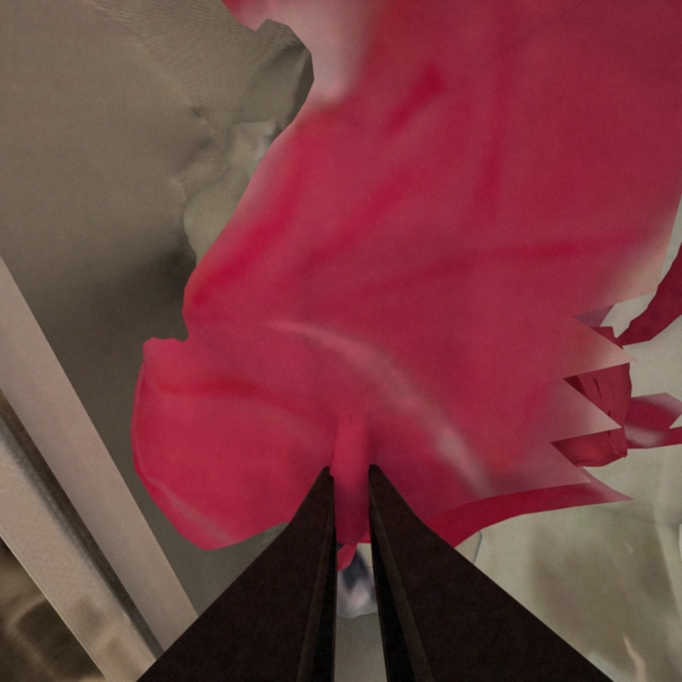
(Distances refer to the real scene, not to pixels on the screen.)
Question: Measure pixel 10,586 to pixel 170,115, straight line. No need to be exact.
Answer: About 28 cm

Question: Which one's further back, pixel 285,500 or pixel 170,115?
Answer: Pixel 170,115

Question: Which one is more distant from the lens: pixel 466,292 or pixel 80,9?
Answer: Pixel 80,9

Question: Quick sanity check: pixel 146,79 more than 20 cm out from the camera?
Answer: Yes

